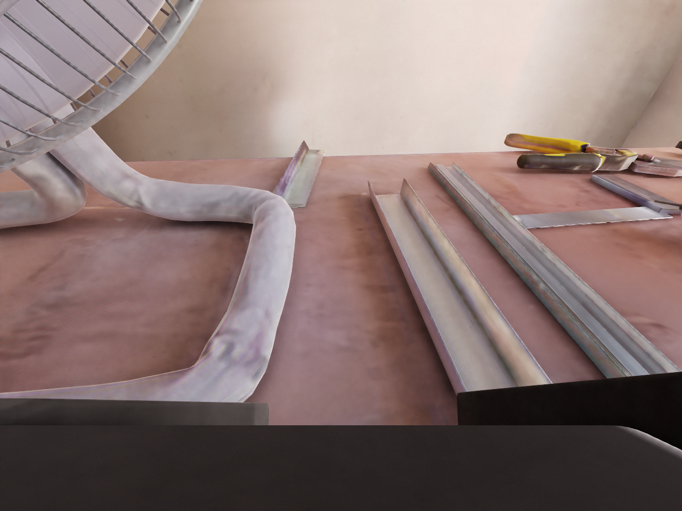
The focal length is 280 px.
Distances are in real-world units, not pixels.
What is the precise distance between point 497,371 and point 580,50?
1.322 metres

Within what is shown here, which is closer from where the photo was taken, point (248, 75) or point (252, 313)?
point (252, 313)

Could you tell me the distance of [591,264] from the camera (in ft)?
0.843

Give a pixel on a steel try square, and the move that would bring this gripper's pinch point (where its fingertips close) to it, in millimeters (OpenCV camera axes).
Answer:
[620,187], offset (358, -143, 275)

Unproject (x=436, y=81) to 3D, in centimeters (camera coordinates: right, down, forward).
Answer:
(33.4, -61.0, 97.8)

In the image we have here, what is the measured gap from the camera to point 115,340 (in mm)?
194

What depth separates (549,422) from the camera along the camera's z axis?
0.052 m

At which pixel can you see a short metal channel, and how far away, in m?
[301, 164], 0.441 m

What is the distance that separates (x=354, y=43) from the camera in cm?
89.0

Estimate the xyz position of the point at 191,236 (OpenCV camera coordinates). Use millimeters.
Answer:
(-156, -20, 292)

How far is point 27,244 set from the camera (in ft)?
0.921

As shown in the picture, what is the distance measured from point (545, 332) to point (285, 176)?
1.068 feet

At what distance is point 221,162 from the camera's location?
0.455m

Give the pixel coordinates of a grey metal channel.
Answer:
(623, 355)

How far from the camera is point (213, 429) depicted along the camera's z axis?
0.020 meters

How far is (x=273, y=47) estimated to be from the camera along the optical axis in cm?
87.6

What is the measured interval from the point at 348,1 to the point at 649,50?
3.514 feet

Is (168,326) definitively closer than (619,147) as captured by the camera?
Yes

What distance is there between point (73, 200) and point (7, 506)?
359 mm

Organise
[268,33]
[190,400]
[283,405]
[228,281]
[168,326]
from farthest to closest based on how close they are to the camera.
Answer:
[268,33]
[228,281]
[168,326]
[283,405]
[190,400]

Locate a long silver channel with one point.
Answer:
(467, 328)
